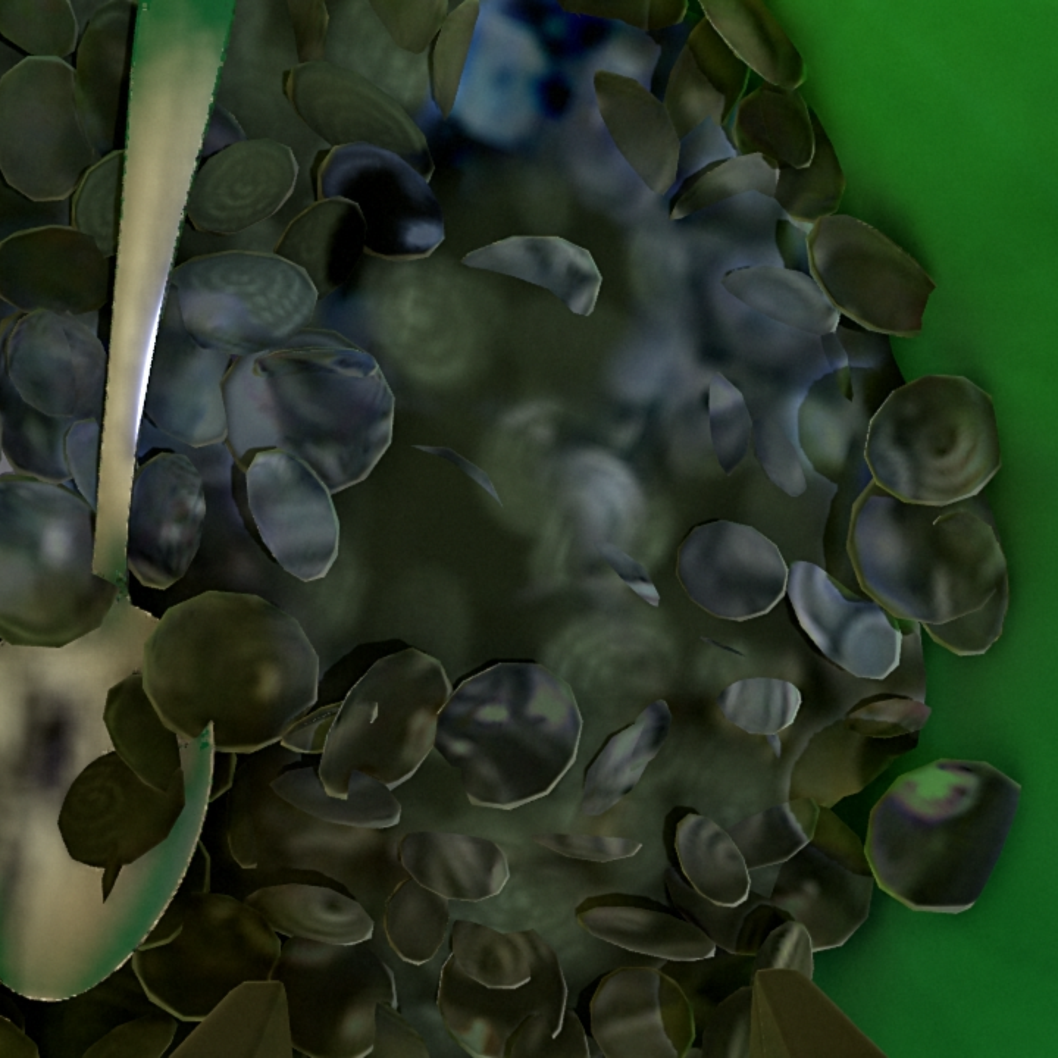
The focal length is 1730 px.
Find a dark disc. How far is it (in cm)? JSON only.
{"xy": [512, 707], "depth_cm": 27.1}
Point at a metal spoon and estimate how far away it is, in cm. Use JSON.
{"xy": [16, 760], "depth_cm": 26.2}
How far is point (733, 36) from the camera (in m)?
0.261
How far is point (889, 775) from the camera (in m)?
0.296
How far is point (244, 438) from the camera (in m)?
0.260
